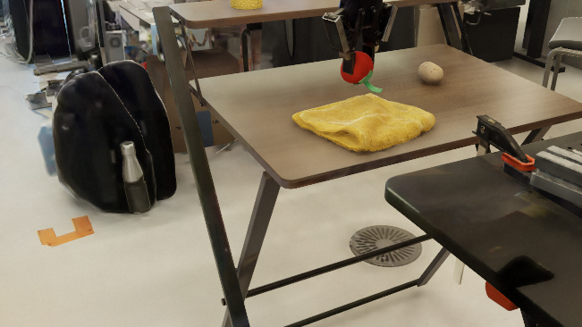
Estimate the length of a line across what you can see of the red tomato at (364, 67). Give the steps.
Real size ≈ 4.7 cm
Endpoints: (359, 83), (369, 56)
Apparent size = √((369 − 359)² + (83 − 56)²) = 29 px
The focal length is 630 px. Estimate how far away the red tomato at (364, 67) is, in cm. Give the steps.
Depth = focal length × real size ÷ apparent size = 630 × 4.7 ÷ 29 = 102.1 cm
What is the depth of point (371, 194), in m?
2.279
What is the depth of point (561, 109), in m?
1.162
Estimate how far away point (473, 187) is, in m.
0.744
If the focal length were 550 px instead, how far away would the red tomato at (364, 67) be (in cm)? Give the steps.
Depth = focal length × real size ÷ apparent size = 550 × 4.7 ÷ 29 = 89.1 cm
